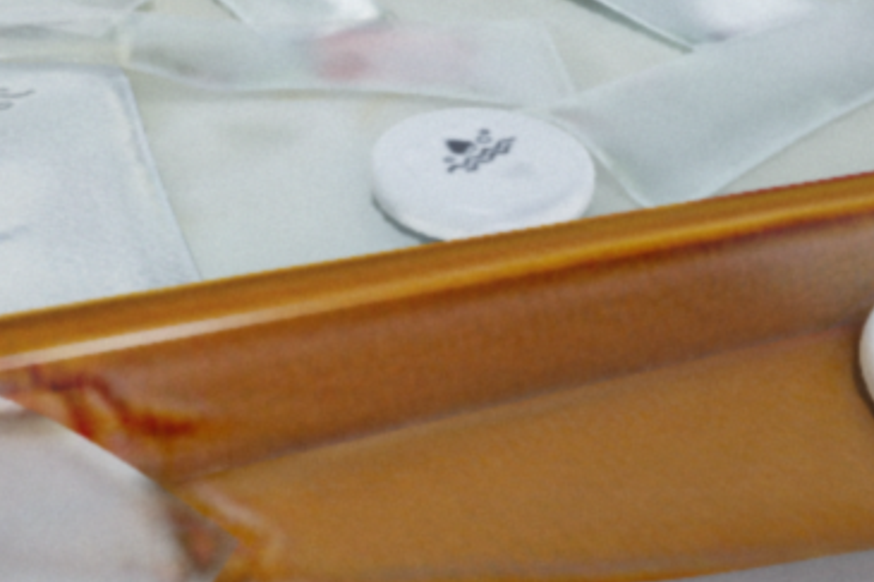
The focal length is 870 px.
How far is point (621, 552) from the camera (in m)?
0.096
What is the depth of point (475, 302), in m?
0.105
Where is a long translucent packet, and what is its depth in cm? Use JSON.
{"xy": [714, 135], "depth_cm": 18.4}
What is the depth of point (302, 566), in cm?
9.3
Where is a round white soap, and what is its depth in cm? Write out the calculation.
Pixel: (453, 168)
Edge pixels: (368, 173), (593, 173)
Span in the image = 593 - 368 = 225 px
Actual span ~ 4.0 cm
Depth = focal length * actual span / span in the image = 870 * 4.0 / 225 = 15.5 cm
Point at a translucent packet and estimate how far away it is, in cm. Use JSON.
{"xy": [465, 46], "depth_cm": 20.7}
